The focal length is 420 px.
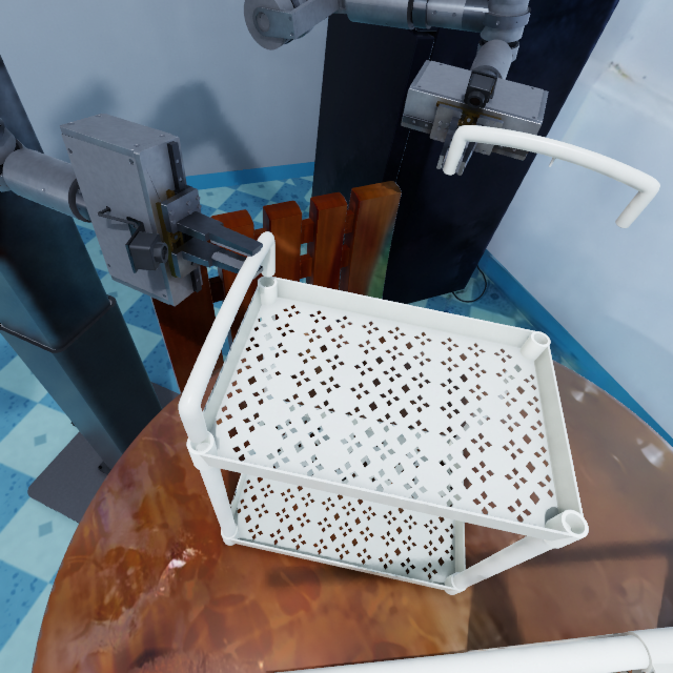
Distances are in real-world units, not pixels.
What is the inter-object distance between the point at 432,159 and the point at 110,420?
118.6 cm

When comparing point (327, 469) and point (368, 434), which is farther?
point (368, 434)

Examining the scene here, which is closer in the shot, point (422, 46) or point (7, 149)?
point (7, 149)

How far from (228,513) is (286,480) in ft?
0.529

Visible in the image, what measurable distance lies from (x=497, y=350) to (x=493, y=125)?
24.4cm

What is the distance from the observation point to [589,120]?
1.512 metres

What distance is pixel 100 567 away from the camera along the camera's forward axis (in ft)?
1.607

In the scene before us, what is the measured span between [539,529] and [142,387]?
3.233 feet

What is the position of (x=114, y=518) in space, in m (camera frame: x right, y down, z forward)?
(-0.280, 0.230, 0.524)

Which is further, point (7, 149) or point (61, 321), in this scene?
point (61, 321)

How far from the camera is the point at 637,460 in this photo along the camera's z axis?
66.2 cm

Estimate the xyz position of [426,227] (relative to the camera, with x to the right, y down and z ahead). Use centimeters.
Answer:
(34.2, -41.4, 157.9)

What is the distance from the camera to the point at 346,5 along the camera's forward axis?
2.069 feet

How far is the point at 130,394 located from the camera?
3.328ft

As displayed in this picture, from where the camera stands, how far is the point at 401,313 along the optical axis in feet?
1.425

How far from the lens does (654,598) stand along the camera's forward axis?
21.13 inches

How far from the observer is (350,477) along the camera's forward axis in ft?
1.085
